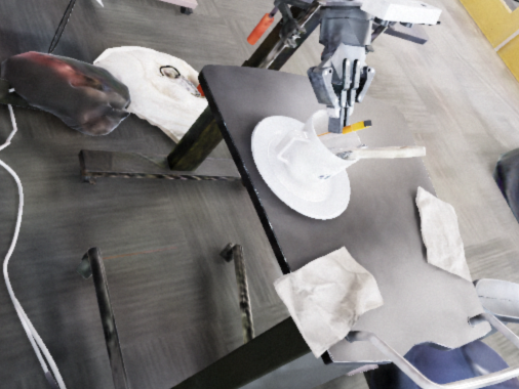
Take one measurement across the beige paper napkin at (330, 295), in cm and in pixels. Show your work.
Real size ~ 10.0 cm
Endpoints: (311, 262), (350, 328)
Size in pixels = sqrt((350 - 311)**2 + (328 - 262)**2) = 77 px
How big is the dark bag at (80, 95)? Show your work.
Real size ~ 37.0 cm
Endpoints: (1, 68), (130, 113)
Size in pixels = sqrt((130 - 1)**2 + (113 - 68)**2) = 137 px
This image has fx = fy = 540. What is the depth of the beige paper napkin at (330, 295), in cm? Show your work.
Depth = focal length * real size / size in pixels = 540 * 10.0 / 77 = 70.1 cm
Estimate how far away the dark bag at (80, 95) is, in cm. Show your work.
Depth = focal length * real size / size in pixels = 540 * 37.0 / 137 = 145.8 cm
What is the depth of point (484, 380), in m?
0.669
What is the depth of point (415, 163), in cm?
106.1
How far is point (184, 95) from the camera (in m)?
1.727
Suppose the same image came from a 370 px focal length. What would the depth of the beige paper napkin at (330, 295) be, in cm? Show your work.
Depth = focal length * real size / size in pixels = 370 * 10.0 / 77 = 48.1 cm
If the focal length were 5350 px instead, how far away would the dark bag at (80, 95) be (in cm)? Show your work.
Depth = focal length * real size / size in pixels = 5350 * 37.0 / 137 = 1444.9 cm
